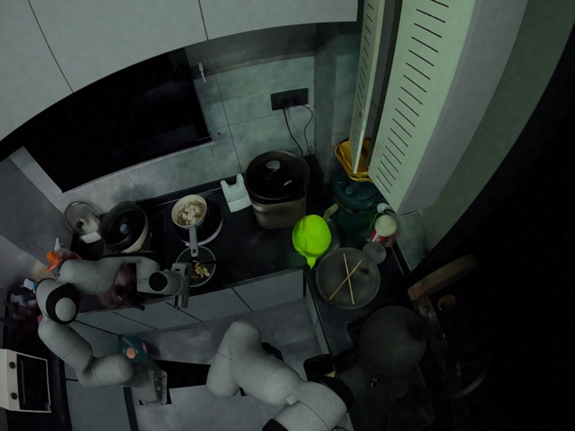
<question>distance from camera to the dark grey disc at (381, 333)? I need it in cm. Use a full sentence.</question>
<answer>The distance from the camera to the dark grey disc at (381, 333) is 102.5 centimeters.</answer>
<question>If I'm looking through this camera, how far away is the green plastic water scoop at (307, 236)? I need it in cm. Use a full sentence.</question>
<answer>In this image, the depth of the green plastic water scoop at (307, 236) is roughly 127.6 centimeters.</answer>
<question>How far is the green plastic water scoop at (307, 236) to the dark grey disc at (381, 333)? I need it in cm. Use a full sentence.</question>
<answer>Going straight from the green plastic water scoop at (307, 236) to the dark grey disc at (381, 333) covers 58.0 centimeters.</answer>
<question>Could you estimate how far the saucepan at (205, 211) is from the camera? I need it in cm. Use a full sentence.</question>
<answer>The image puts the saucepan at (205, 211) at a depth of 121.4 centimeters.</answer>
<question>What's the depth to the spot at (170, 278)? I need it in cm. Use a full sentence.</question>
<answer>The image puts the spot at (170, 278) at a depth of 84.8 centimeters.</answer>
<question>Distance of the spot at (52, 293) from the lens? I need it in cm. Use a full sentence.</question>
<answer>The spot at (52, 293) lies at roughly 47.7 centimeters from the camera.</answer>
